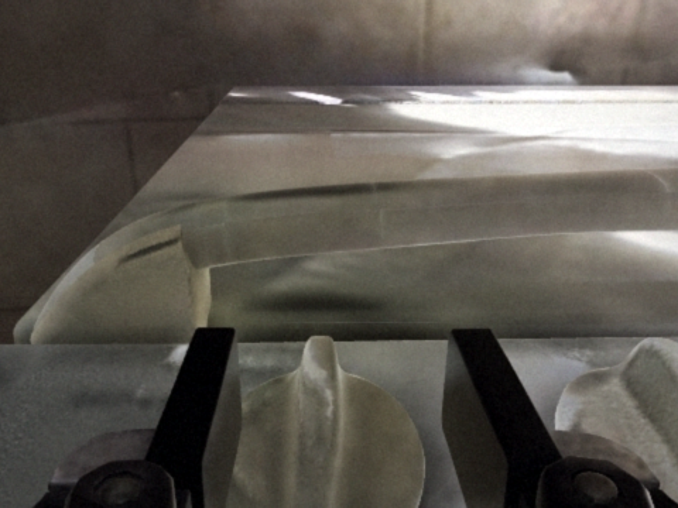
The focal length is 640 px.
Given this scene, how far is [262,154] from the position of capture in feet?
1.570

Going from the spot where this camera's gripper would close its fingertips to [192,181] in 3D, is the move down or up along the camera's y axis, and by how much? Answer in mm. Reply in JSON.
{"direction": "up", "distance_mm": 68}

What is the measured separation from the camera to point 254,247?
7.94 inches

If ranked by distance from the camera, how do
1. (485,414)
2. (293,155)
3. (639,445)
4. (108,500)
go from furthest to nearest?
(293,155)
(639,445)
(485,414)
(108,500)

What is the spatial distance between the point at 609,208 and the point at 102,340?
166 millimetres

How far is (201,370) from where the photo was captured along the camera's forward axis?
0.320ft

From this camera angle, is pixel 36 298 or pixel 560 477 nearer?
pixel 560 477

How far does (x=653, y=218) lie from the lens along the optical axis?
0.203 meters

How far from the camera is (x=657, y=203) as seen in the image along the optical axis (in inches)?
7.94

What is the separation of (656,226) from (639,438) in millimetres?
77

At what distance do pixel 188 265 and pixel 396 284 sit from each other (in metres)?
0.088

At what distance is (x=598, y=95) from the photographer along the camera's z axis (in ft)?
2.645

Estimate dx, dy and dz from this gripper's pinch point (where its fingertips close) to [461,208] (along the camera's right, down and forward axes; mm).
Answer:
(37, -36, 82)

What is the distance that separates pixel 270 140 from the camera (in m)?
0.531

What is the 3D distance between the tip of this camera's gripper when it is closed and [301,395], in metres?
0.029

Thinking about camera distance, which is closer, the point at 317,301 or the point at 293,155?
the point at 317,301

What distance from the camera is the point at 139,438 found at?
0.283 ft

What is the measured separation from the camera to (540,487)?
72 mm

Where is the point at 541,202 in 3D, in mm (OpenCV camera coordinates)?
(62, -16, 201)

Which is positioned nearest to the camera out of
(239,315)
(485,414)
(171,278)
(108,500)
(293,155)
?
(108,500)

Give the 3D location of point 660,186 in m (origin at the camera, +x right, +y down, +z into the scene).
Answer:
(0.100, -0.021, 0.204)

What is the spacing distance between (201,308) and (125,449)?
13.0 cm

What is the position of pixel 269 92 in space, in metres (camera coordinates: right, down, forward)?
(-0.090, -0.207, 0.817)

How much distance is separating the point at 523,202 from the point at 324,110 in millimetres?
510

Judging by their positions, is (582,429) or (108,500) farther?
(582,429)

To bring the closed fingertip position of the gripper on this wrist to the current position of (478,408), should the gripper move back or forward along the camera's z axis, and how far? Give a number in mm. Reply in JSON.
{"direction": "back", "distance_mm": 25}

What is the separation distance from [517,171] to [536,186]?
0.780 feet
